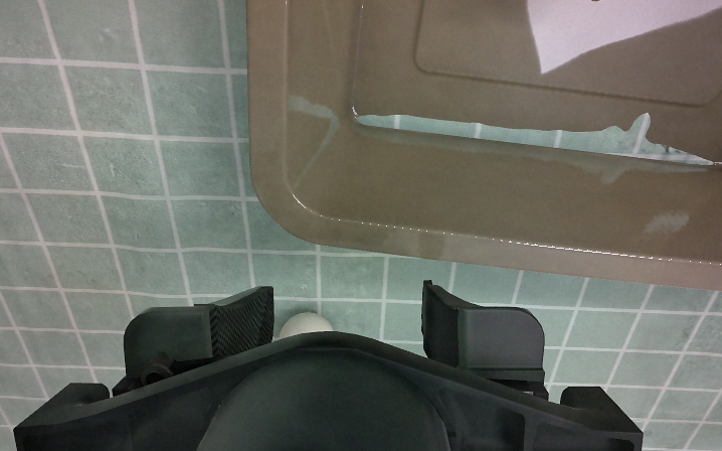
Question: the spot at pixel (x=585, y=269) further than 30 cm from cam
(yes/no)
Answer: No

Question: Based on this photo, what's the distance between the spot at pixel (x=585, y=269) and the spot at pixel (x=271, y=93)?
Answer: Roughly 15.1 cm

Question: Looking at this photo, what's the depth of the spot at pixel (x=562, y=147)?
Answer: Roughly 24.5 cm

